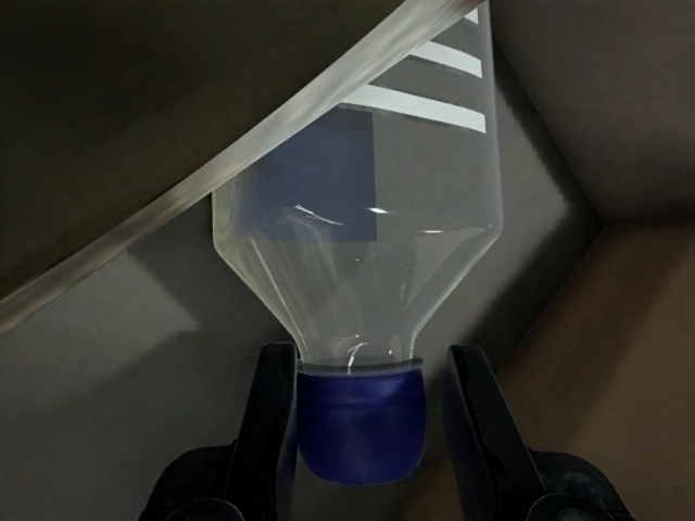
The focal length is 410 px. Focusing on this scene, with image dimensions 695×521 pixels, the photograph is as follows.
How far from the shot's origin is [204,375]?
11.8cm

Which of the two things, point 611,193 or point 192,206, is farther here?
point 611,193

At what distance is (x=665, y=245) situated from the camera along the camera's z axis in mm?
169

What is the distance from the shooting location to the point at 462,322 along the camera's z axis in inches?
6.27

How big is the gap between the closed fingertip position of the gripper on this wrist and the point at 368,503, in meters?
0.066

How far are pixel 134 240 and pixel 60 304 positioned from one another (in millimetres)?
104

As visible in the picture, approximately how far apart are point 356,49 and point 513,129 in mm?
185

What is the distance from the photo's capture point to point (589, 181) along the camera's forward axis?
193 mm

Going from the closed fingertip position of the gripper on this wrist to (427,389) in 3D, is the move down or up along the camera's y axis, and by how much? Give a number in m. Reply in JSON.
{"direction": "down", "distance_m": 0.019}

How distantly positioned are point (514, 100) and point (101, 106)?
188 millimetres

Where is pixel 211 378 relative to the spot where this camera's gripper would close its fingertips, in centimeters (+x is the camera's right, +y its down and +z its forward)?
(-4.4, 0.6, 2.1)

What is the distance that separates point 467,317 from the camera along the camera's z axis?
0.161 m

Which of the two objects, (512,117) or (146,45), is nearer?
(146,45)

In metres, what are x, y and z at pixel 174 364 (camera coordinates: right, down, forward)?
(-0.048, 0.029, 0.114)

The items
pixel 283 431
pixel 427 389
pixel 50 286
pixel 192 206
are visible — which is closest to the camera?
pixel 50 286

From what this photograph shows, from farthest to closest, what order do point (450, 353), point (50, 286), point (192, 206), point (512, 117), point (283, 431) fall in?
1. point (512, 117)
2. point (192, 206)
3. point (450, 353)
4. point (283, 431)
5. point (50, 286)

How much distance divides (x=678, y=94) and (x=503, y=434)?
0.151 m

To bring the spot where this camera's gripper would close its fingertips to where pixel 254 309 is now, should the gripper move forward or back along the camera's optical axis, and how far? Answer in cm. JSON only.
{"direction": "forward", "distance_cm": 2.8}

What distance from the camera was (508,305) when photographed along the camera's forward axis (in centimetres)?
17.1

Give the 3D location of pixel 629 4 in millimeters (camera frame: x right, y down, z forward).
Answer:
(96, -87, 141)

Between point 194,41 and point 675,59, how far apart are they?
17.3 centimetres

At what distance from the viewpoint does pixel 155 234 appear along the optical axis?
0.115 m

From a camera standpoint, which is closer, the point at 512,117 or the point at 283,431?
the point at 283,431

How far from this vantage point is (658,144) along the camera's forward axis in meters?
0.162

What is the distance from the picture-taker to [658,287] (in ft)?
0.500

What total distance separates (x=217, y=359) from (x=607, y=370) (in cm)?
12.5

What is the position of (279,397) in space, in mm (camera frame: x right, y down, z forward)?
(-13, 25, 76)
